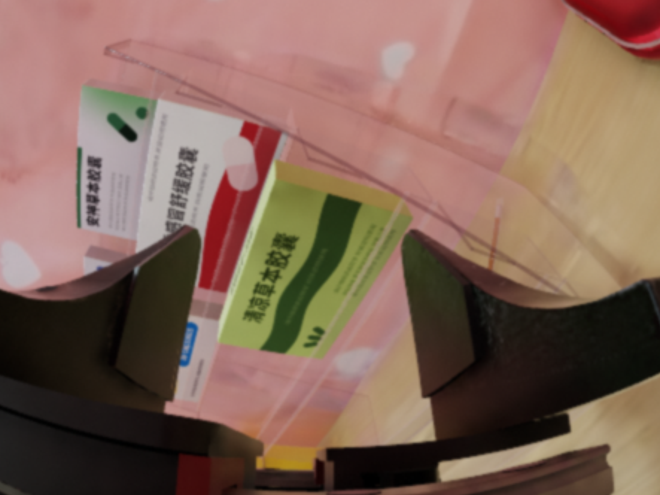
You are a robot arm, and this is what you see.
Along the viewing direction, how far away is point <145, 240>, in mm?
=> 217 mm, roughly.
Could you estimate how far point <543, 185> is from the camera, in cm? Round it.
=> Maybe 27 cm.
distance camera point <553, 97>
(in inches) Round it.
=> Its depth is about 10 in.
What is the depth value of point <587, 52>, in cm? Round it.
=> Maybe 22 cm.
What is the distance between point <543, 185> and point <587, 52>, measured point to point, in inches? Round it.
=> I'd say 5 in.
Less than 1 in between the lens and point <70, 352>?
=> no
